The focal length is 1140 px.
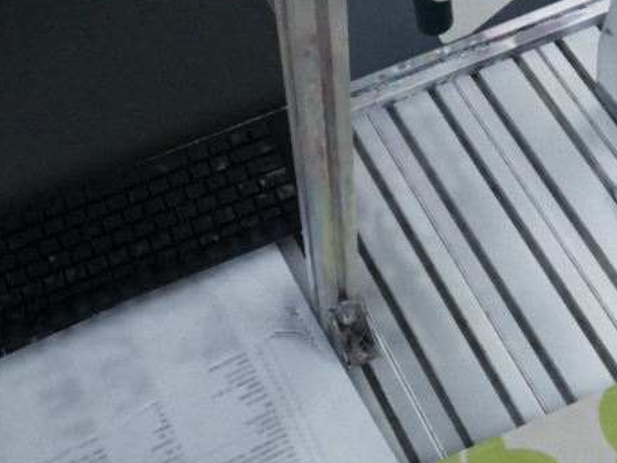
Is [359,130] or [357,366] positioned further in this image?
[359,130]

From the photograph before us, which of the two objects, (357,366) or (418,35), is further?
(418,35)

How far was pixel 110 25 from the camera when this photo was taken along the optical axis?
1377 millimetres

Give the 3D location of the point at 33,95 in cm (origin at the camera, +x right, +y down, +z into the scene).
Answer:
(-32.3, -16.0, 132.7)

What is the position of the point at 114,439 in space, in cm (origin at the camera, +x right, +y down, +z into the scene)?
(-14.0, 14.9, 81.6)

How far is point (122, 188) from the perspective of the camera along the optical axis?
89.4cm

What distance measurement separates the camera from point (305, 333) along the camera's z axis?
33.31 inches

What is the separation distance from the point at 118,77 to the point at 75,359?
0.557m

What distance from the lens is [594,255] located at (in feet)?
2.891

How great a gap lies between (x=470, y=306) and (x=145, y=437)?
25.8cm

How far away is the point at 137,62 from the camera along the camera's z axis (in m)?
1.343

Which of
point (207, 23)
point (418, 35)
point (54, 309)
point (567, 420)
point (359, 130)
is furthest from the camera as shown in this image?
point (418, 35)

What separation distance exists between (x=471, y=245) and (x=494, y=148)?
91 mm

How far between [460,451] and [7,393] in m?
0.334

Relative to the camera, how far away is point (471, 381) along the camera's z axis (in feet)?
2.710

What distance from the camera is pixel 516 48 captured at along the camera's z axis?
970 mm

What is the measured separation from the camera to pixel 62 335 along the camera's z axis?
862 mm
